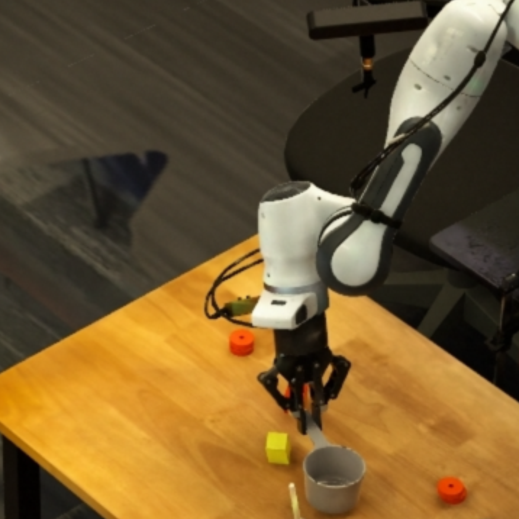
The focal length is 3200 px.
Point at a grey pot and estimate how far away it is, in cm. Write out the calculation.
Location: (344, 473)
Endpoints: (303, 461), (365, 463)
Span in pixels = sqrt((365 - 303)^2 + (463 - 461)^2) = 62 px
Actual span: about 8.6 cm
Distance = focal length * actual span / span in pixels = 3200 * 8.6 / 62 = 443.9 cm
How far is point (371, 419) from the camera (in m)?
4.580
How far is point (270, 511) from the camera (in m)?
4.433
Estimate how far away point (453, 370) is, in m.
4.663
